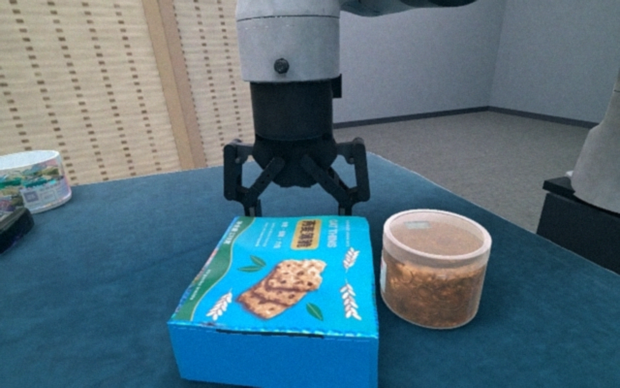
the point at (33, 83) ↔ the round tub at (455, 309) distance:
88 centimetres.
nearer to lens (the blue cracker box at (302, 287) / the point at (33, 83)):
The blue cracker box at (302, 287).
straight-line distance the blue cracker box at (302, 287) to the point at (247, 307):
4 centimetres.
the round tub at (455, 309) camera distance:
26 centimetres.
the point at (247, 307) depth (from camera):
23 centimetres.
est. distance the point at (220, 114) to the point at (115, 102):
26 centimetres.
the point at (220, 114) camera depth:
95 centimetres.
